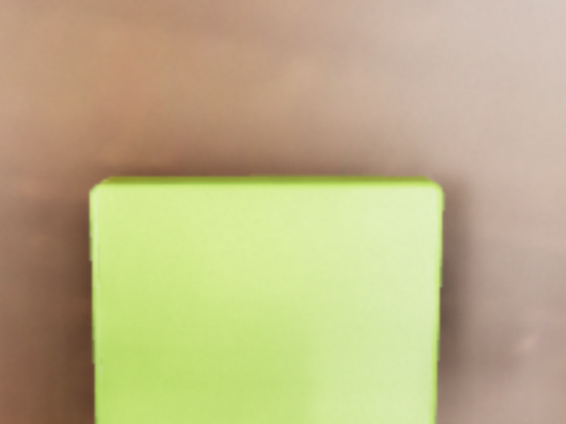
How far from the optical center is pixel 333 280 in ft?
0.381

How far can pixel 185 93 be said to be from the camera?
0.121m

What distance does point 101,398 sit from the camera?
118mm

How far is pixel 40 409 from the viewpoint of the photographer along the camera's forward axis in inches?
5.05

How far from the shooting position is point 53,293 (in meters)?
0.125

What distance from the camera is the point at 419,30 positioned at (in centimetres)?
12.0

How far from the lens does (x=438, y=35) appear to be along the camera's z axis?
12.0 centimetres

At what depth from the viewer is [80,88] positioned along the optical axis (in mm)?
121

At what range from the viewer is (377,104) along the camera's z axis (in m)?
0.121
